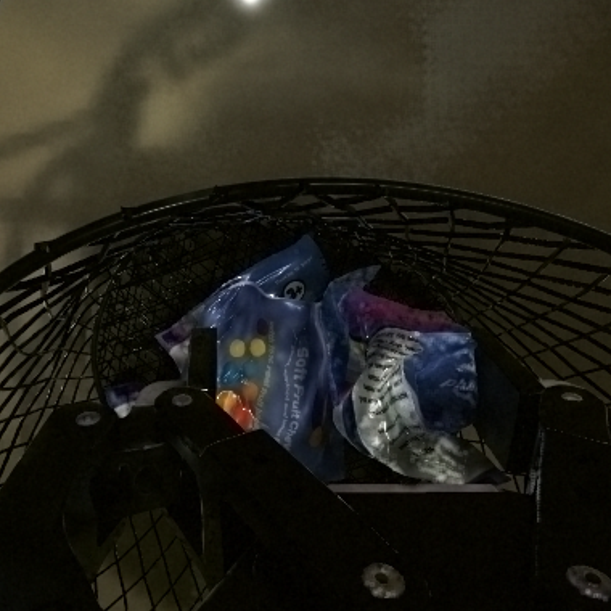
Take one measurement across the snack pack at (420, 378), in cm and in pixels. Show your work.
True span: about 3.9 cm
Edges: (332, 401), (475, 365)
Span in pixels = sqrt((475 - 332)^2 + (401 - 365)^2) = 147 px
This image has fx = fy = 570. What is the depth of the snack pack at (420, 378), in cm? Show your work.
Distance = focal length * true span / span in pixels = 570 * 3.9 / 147 = 15.1 cm
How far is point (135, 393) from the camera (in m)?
0.216
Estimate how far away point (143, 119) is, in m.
0.196
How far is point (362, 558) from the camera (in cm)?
7.3
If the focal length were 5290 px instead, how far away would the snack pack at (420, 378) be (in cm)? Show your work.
Distance = focal length * true span / span in pixels = 5290 * 3.9 / 147 = 140.3 cm
